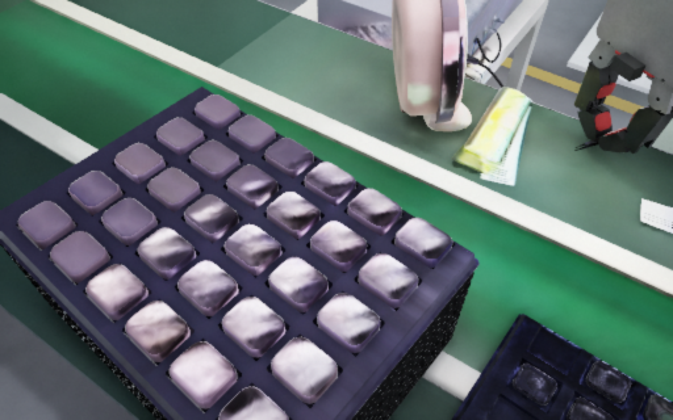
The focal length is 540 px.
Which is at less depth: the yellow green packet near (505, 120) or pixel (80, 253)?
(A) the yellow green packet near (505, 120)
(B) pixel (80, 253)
(B)
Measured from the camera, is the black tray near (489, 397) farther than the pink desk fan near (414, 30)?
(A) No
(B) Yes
(A)
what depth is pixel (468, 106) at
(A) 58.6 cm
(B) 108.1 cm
(B)
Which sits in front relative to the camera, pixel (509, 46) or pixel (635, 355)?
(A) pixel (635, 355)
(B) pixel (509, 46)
(A)
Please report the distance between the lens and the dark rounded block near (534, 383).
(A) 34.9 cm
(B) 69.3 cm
(B)
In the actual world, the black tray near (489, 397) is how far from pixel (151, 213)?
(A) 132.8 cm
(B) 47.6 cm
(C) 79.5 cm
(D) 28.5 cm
(B)
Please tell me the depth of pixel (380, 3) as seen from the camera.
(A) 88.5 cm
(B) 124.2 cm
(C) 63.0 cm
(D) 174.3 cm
(B)
